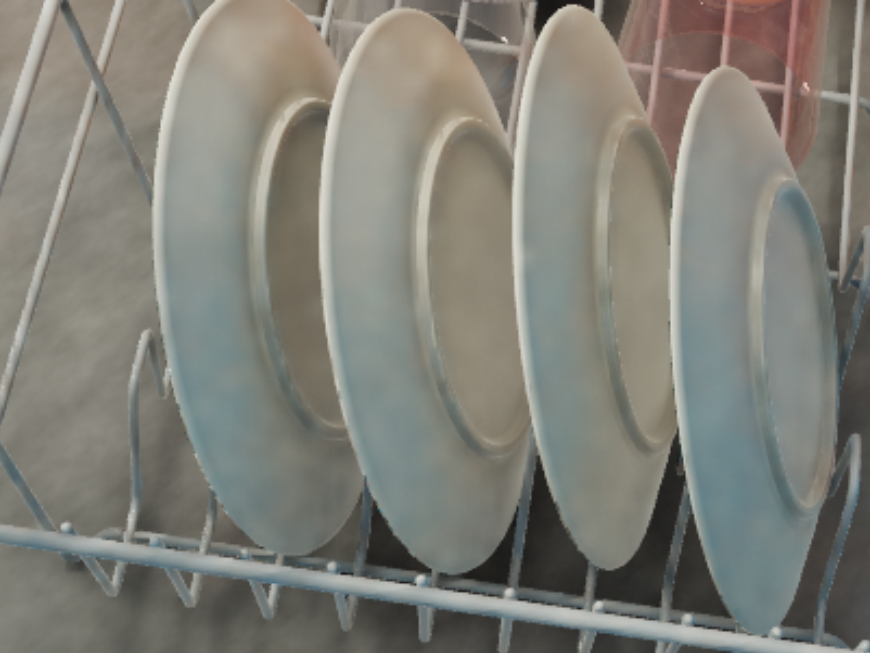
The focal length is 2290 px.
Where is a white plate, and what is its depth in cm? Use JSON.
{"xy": [604, 267], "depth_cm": 68.2}
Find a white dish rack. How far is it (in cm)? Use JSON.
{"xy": [662, 634], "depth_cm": 63.9}
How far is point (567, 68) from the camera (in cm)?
69.2
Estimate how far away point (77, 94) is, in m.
0.872
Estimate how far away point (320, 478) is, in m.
0.724
